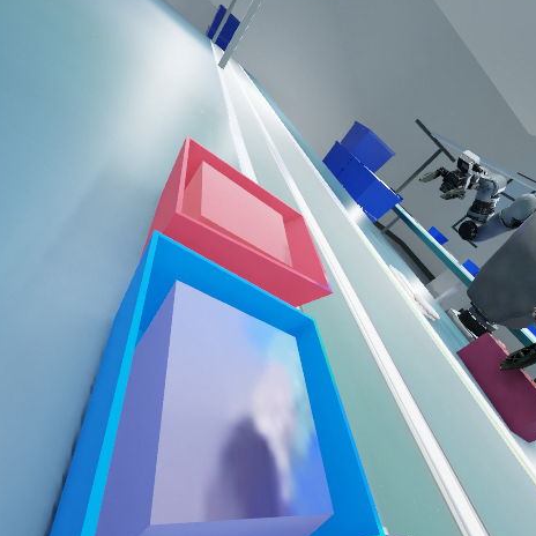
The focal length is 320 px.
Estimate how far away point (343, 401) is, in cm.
28.2
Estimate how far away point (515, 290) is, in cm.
79.1
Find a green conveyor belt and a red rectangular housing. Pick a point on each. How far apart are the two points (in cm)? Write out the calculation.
Green conveyor belt: pixel (477, 459), depth ≈ 37.1 cm
Red rectangular housing: pixel (528, 424), depth ≈ 49.9 cm
Difference in the image plane ≈ 17.9 cm
Depth difference = 49.9 - 37.1 = 12.8 cm
Total distance = √(difference in the image plane² + depth difference²) = √(17.9² + 12.8²) = 22.0 cm
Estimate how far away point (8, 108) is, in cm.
27.2
